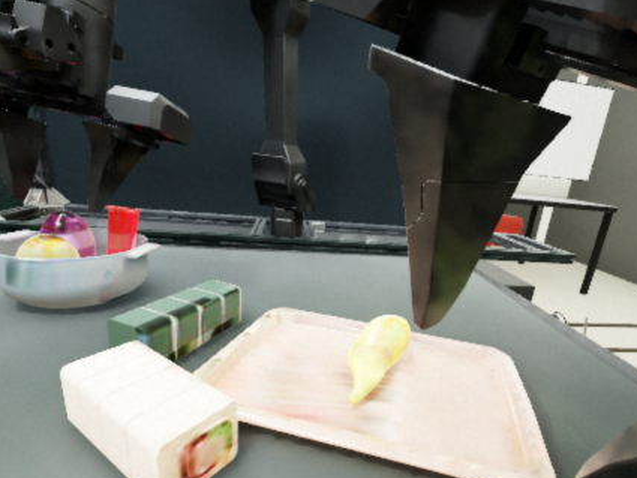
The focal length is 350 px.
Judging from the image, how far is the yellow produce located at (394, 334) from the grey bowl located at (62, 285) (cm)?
About 27.9 cm.
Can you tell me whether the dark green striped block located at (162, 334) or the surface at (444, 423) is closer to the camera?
The surface at (444, 423).
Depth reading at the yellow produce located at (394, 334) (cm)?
About 25.4 cm.
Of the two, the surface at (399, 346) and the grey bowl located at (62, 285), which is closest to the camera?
The surface at (399, 346).
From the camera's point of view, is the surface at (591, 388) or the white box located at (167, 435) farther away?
The surface at (591, 388).
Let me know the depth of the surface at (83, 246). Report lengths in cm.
About 38.3 cm.
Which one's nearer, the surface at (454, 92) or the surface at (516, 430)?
The surface at (454, 92).
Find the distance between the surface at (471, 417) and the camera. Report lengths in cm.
About 21.0 cm.
